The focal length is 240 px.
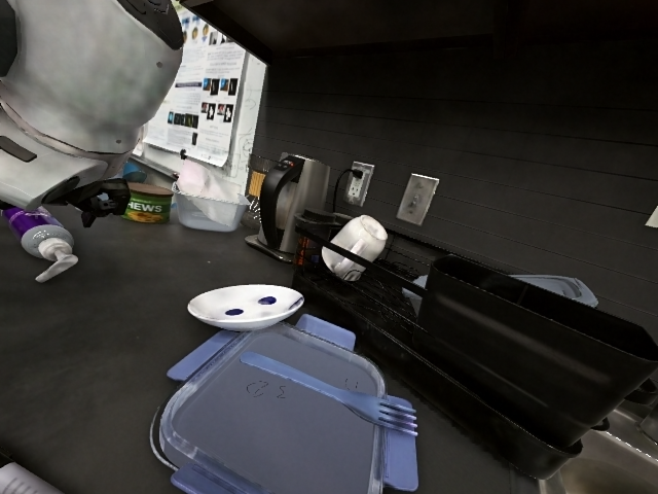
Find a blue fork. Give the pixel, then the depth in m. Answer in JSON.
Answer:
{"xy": [356, 401], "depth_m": 0.224}

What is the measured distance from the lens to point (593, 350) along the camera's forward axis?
0.16 meters

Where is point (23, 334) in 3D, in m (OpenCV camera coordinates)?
(-0.282, 0.081, 0.220)

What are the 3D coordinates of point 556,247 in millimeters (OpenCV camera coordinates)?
(413, 1, 433)

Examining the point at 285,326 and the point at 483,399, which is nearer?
the point at 483,399

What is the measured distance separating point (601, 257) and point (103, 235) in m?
0.88

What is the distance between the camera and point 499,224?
1.569ft

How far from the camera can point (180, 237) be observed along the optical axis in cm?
53.1

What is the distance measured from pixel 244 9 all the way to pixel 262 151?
0.36 m

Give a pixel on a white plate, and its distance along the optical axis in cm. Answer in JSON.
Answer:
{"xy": [251, 306], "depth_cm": 32.8}

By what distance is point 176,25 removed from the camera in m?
0.18

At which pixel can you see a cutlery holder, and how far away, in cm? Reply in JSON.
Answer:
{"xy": [482, 325], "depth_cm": 21.3}

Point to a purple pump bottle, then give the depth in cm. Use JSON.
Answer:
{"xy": [36, 239], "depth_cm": 31.1}

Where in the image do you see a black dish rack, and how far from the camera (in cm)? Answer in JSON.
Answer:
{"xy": [375, 330], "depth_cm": 29.4}

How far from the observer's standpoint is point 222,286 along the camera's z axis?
38.6cm

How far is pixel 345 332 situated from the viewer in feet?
1.02

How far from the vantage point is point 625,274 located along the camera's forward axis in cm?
38.8

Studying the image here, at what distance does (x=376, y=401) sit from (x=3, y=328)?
1.161 ft

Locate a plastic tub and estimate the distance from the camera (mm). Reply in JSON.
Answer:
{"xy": [203, 213], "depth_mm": 577}

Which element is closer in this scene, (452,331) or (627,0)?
(452,331)

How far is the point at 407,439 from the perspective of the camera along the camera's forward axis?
0.20 metres

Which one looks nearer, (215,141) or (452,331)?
(452,331)

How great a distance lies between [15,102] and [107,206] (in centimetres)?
19.2
